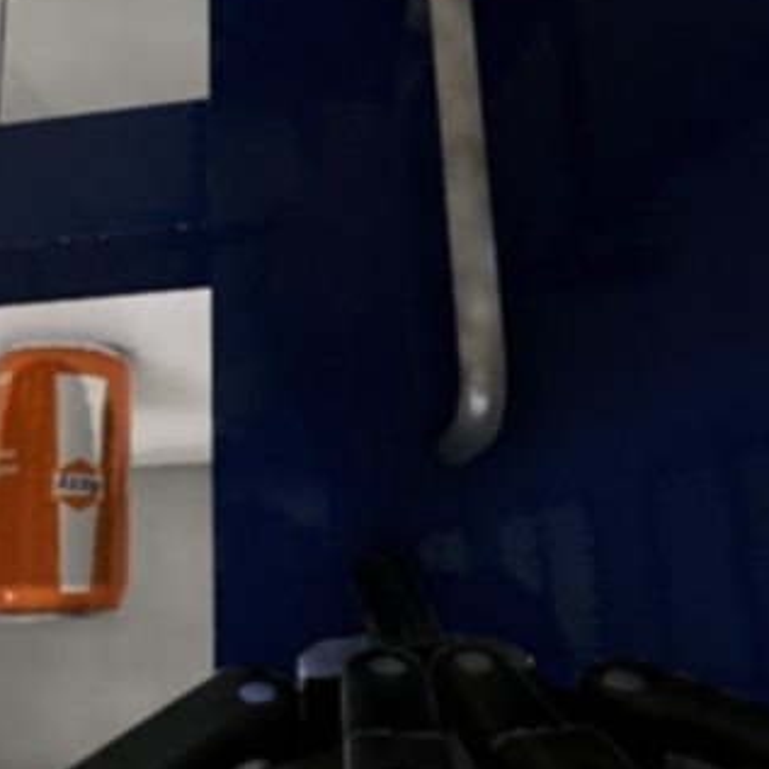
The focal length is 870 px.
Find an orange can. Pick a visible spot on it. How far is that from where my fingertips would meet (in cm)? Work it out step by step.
Where the fingertips would meet: pixel (375, 608), depth ~ 16.6 cm
Orange can: pixel (73, 544), depth ~ 31.5 cm
Forward = object depth - fingertip depth = 31.5 - 16.6 = 14.9 cm
Right of the fingertips ~ -9.1 cm
Down from the fingertips ~ 1.4 cm
Distance = sqrt(forward**2 + right**2 + down**2) = sqrt(14.9**2 + (-9.1)**2 + 1.4**2) = 17.5 cm
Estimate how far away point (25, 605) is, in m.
0.310
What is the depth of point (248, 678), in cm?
11.6
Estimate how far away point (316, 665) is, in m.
0.130
